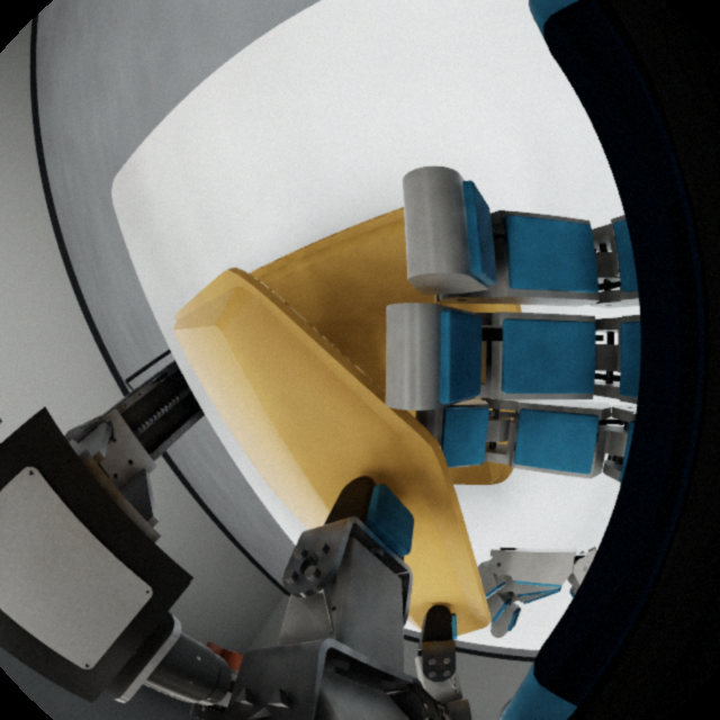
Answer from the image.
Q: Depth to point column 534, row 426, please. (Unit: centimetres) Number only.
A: 10.7
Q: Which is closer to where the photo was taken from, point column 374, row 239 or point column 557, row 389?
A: point column 557, row 389
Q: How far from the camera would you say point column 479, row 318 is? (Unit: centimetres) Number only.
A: 8.3
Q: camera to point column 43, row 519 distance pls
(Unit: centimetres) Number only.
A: 20.5
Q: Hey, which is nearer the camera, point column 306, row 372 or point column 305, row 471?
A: point column 306, row 372
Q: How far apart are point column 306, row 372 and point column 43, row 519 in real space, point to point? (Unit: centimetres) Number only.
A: 38.6
